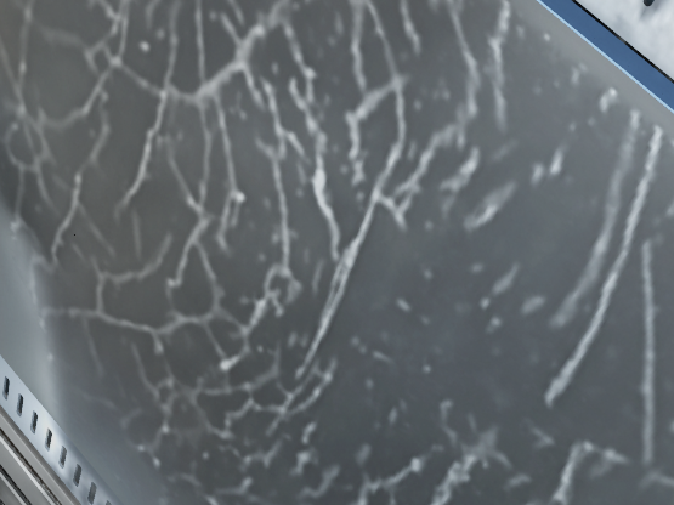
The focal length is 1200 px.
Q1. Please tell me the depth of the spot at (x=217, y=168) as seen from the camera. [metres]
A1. 0.362 metres

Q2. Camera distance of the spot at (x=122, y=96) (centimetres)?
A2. 38.4 centimetres

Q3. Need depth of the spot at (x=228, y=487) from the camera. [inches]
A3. 17.3 inches

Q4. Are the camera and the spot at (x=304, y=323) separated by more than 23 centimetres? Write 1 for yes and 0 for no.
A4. 1

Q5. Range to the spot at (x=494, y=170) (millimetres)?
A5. 280 millimetres

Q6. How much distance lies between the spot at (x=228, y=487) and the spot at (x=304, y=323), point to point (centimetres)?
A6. 10.5 centimetres

